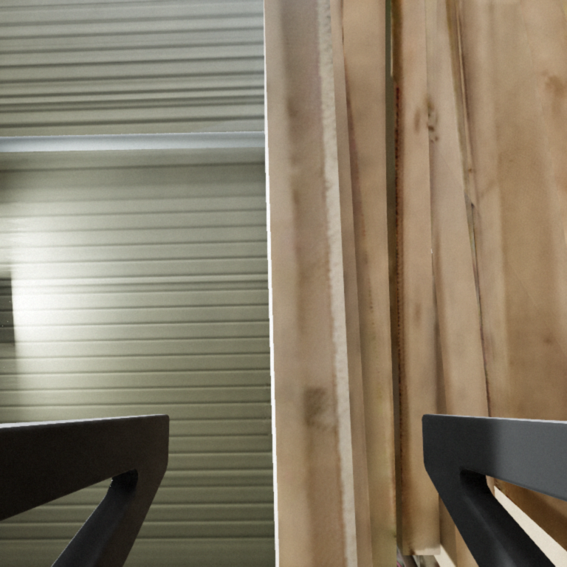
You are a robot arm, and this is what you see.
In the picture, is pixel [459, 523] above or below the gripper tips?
Below.
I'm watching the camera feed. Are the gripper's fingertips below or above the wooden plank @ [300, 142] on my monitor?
Below.
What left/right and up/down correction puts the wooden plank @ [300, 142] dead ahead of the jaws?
Right by 0.2 centimetres, up by 9.1 centimetres.
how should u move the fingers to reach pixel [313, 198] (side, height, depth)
Right by 0.6 centimetres, up by 7.2 centimetres, forward by 0.7 centimetres.
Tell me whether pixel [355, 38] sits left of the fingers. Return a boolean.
False
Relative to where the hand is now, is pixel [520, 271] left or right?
Right.
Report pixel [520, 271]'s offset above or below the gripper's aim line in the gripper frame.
Up by 5.4 centimetres.
